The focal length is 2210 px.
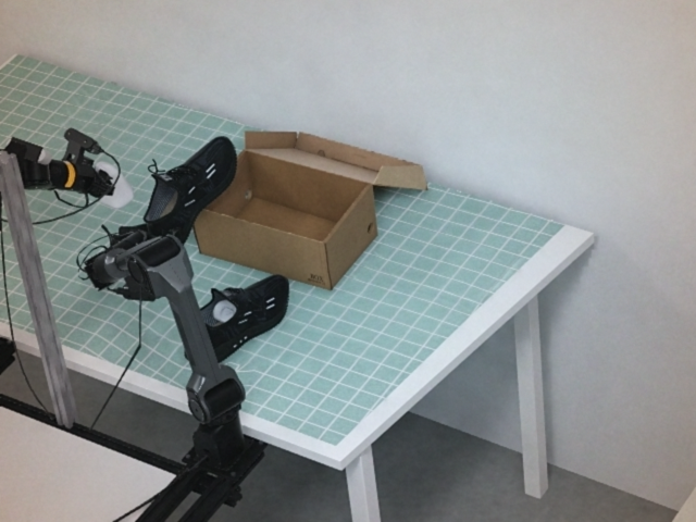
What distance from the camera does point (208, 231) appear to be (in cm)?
454.1

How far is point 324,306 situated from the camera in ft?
14.554

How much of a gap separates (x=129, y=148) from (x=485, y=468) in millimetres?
1098

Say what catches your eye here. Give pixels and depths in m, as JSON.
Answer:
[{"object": "black shoe", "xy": [170, 203], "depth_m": 4.479}, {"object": "brown cardboard shoe box", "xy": [320, 195], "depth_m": 4.612}]

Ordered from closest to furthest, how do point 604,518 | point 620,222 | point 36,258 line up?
1. point 36,258
2. point 620,222
3. point 604,518

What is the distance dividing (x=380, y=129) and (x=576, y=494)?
961 mm

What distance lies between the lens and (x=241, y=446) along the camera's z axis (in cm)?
414.6

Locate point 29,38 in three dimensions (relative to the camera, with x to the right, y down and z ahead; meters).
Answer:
(-0.754, -0.527, 5.242)

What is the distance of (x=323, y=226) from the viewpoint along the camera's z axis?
4631 mm

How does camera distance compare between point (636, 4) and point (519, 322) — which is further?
point (519, 322)

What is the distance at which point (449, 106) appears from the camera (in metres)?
4.583

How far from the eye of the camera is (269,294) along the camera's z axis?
439.6 centimetres

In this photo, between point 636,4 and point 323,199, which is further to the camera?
point 323,199

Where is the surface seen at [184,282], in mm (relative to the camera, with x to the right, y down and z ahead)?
(-296, 38, 3992)

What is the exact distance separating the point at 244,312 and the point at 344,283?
0.835ft

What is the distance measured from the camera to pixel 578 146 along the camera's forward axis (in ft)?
14.586

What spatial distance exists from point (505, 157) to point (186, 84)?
83.9 centimetres

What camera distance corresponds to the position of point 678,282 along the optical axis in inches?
177.69
